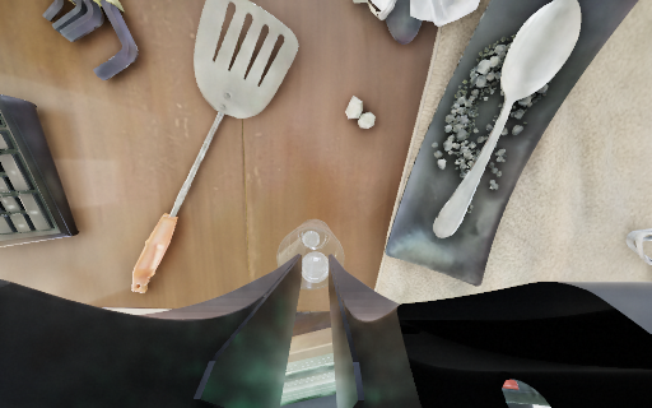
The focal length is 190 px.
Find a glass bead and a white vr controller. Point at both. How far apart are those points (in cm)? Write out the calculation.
Glass bead: at (316, 268), depth ≈ 11.5 cm
White vr controller: at (629, 241), depth ≈ 20.1 cm
Offset across the image ≈ 32.7 cm
Depth offset = 20.1 − 11.5 = 8.6 cm
Total distance = √(offset across the image² + depth offset²) = √(32.7² + 8.6²) = 33.8 cm
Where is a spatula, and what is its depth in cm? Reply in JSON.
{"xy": [223, 98], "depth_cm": 17.9}
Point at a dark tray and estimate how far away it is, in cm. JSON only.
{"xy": [417, 216], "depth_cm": 18.6}
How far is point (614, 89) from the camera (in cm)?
18.3
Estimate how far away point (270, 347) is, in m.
0.060
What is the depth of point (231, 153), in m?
0.197
